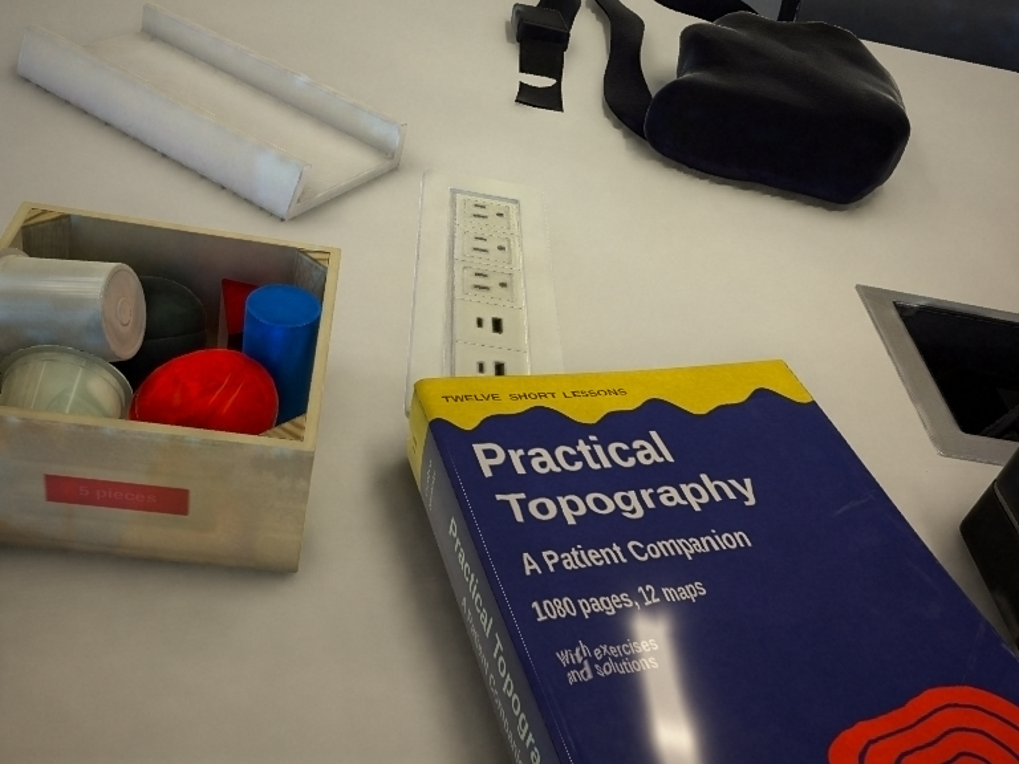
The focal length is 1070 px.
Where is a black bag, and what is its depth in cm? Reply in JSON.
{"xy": [782, 134], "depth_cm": 73.6}
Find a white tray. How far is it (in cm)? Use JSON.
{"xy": [216, 113], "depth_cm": 65.6}
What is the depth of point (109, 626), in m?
0.366
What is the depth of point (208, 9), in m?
0.798
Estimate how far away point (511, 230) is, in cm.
63.7
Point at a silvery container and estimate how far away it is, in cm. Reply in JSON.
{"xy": [52, 304], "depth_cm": 38.8}
